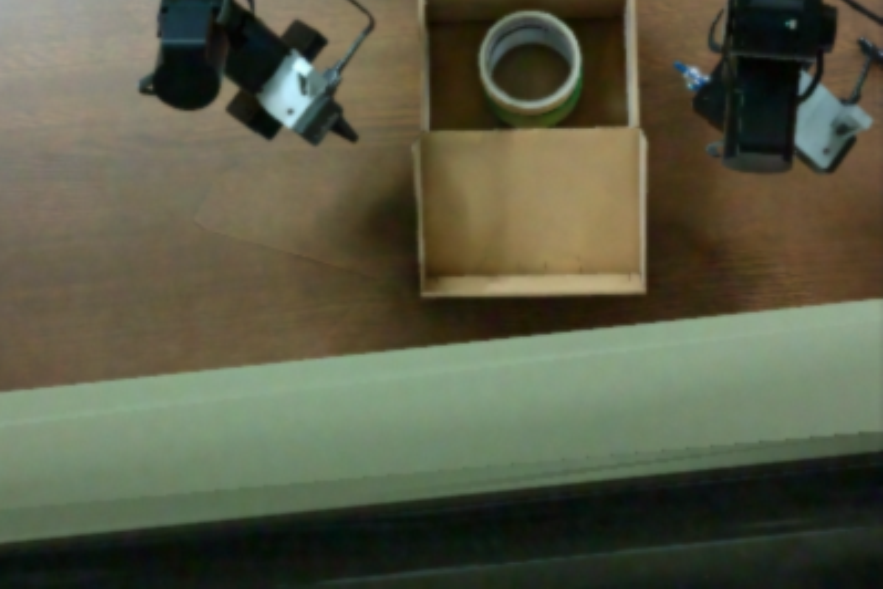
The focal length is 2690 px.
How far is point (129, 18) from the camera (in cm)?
250.7
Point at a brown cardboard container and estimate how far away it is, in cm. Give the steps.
Position in the image: (474, 187)
Endpoints: (416, 139), (646, 139)
Apparent size = 646 - 416 = 230 px
Real size: about 20.1 cm
Distance from the camera = focal length * real size / apparent size = 2690 * 20.1 / 230 = 235.1 cm
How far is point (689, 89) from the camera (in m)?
2.452
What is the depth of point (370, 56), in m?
2.482
